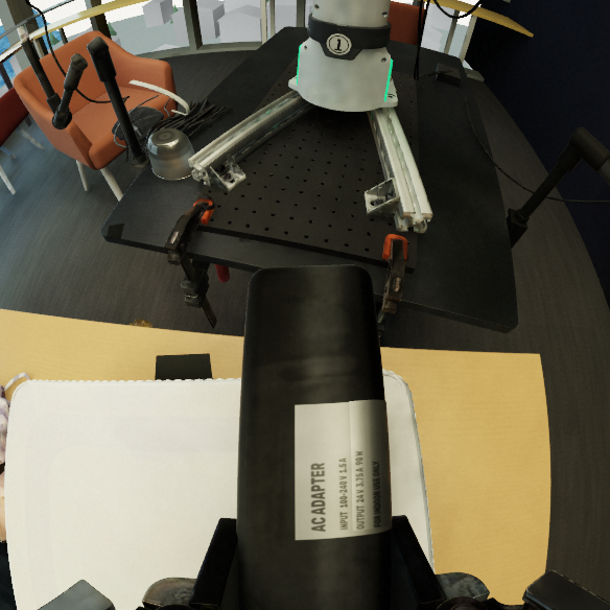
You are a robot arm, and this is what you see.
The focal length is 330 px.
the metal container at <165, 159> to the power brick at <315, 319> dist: 0.455 m
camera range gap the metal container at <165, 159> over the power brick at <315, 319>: 0.334 m
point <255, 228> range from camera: 0.409 m
